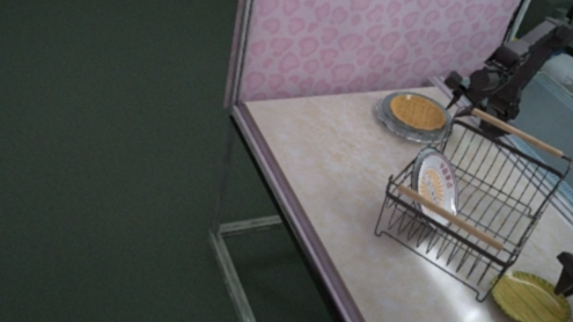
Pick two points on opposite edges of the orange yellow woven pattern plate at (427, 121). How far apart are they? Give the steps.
Physical span ~ 17.7 cm
Edge pixels: (392, 99), (443, 125)
Apparent span = sqrt((443 - 392)**2 + (125 - 99)**2) = 57 px
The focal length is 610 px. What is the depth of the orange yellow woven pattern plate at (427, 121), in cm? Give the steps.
Depth = focal length * physical span / apparent span = 610 * 17.7 / 57 = 189.4 cm
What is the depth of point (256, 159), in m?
1.73
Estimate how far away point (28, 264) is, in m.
2.18
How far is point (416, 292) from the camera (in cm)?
139.0
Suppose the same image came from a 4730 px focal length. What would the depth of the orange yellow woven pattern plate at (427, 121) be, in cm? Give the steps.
Depth = focal length * physical span / apparent span = 4730 * 17.7 / 57 = 1468.8 cm
